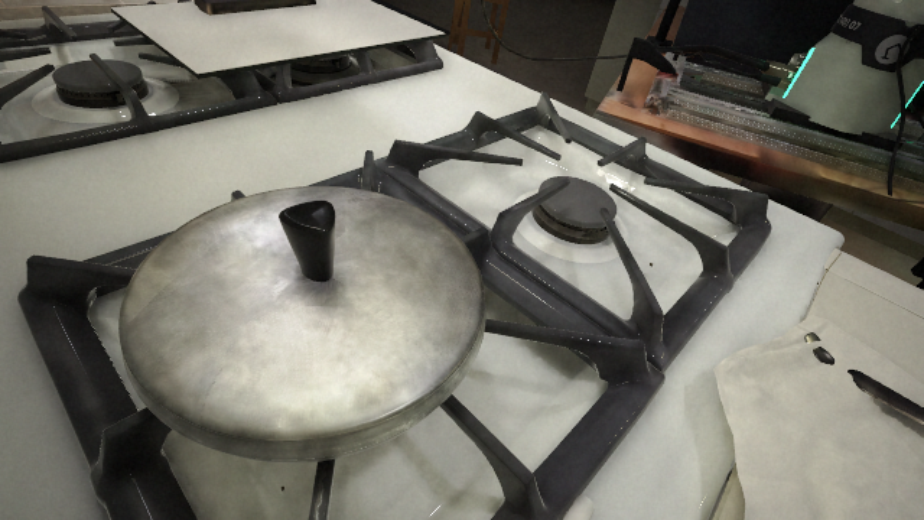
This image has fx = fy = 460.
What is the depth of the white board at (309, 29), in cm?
51.8
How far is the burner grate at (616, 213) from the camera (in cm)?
37.4
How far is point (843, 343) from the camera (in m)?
0.284
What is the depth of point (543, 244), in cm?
36.6
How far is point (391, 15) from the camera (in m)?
0.595
